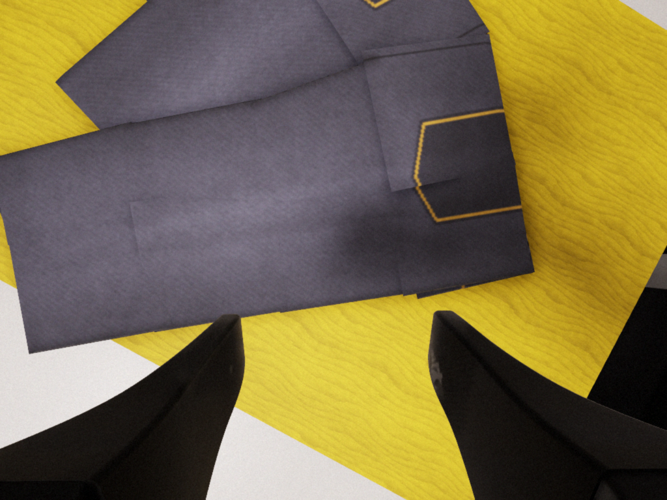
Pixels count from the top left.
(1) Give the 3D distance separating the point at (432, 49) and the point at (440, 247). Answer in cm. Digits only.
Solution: 12
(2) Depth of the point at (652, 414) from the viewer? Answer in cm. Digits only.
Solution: 59
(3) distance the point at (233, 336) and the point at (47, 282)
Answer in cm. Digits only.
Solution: 18
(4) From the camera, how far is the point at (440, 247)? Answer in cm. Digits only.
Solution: 23
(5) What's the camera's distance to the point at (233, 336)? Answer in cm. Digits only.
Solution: 11
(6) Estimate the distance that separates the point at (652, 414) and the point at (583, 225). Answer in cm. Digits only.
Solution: 56
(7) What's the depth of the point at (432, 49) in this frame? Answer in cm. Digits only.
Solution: 22
